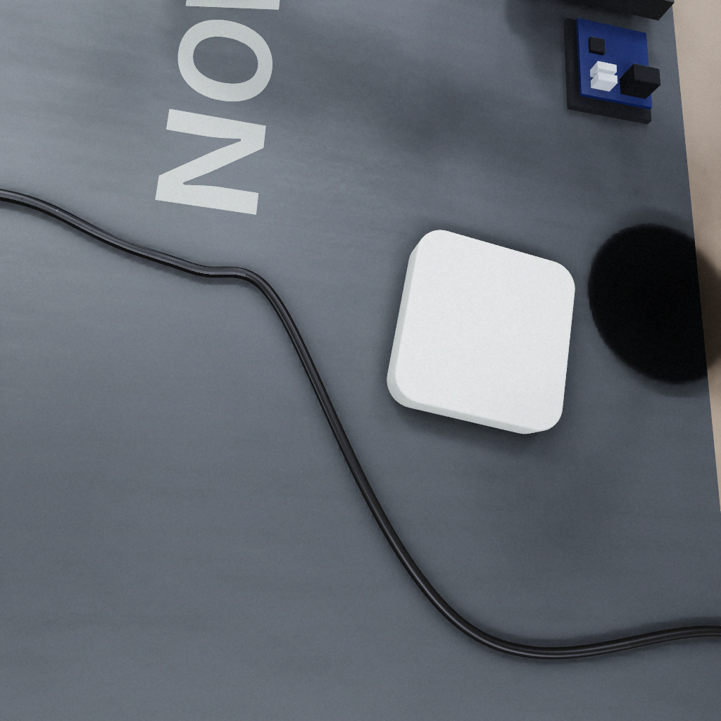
> How far is point (464, 289) to the black cable at (51, 210)?
The direct distance between point (464, 289) and the black cable at (51, 210) works out to 16.0 centimeters.
> Depth of point (168, 200) from the viewer?
Point (168, 200) is at a depth of 22.7 centimeters.
> For this image, determine the depth of the black cable at (51, 210).
The camera sees the black cable at (51, 210) at a depth of 21.2 centimeters.
> how far away is point (641, 43) from the camera in this shot
Measured from the camera, point (641, 43) is 28.5 centimeters away.
> the depth at point (490, 390)?
Along the camera's viewing axis, point (490, 390) is 22.2 centimeters out.
> Which of these two is further from the camera: point (5, 405), point (471, 29)?
Given point (5, 405) and point (471, 29), the farther one from the lens is point (471, 29).
> Guess how far point (138, 383) is from the lens.
Looking through the camera, point (138, 383) is about 20.9 centimeters away.
> At what distance from the camera does point (464, 289) appear?
Point (464, 289) sits 22.9 centimeters from the camera.
